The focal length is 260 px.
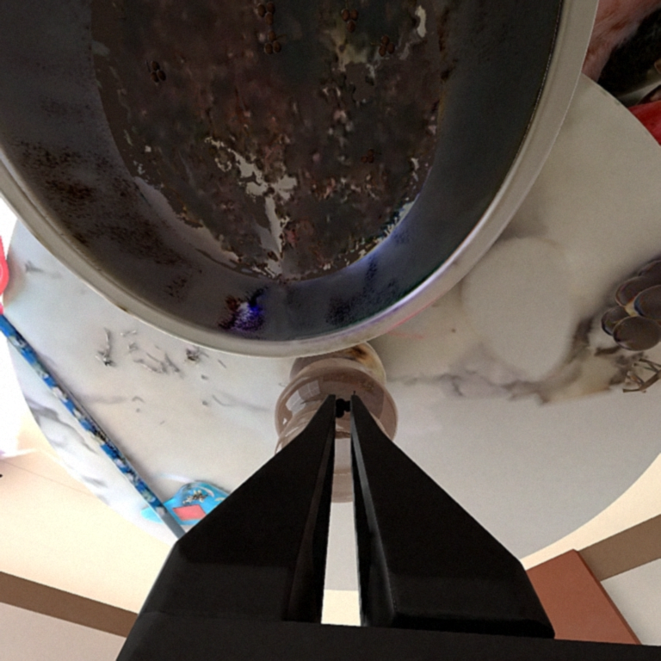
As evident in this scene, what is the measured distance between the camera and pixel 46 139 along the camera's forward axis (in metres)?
0.143

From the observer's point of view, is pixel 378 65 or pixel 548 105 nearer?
pixel 548 105

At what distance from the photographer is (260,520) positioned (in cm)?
4.4

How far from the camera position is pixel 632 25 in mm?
388

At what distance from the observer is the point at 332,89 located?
0.153m

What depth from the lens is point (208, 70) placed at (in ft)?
0.489

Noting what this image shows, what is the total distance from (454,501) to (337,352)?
0.493ft

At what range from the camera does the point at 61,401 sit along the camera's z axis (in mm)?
281

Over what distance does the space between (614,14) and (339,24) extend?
1.820ft

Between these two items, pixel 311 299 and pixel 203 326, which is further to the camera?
pixel 311 299

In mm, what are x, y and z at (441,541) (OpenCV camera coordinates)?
(17, 32, 40)

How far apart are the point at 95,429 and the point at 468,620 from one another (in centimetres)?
39.6

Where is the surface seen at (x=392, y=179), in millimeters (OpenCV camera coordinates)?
(42, -102, 179)

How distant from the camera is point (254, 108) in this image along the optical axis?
15.5 cm

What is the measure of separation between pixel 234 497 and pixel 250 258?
18.5 centimetres

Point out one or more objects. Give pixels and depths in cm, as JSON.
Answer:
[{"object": "pink fly swatter", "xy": [95, 428], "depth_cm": 29.9}]

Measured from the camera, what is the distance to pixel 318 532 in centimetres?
8.1

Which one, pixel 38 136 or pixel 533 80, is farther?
pixel 38 136
